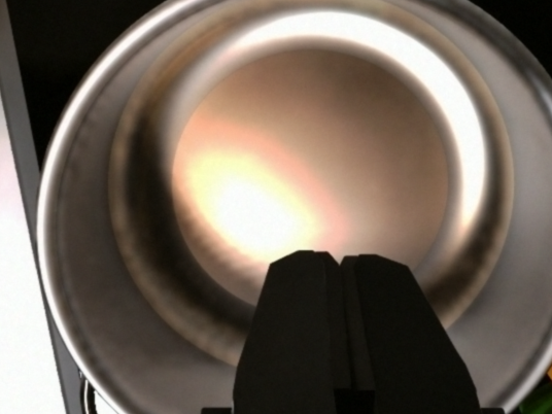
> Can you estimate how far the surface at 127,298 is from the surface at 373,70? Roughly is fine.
9cm.
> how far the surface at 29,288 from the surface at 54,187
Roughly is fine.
8cm.
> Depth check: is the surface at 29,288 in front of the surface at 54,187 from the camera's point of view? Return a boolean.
False
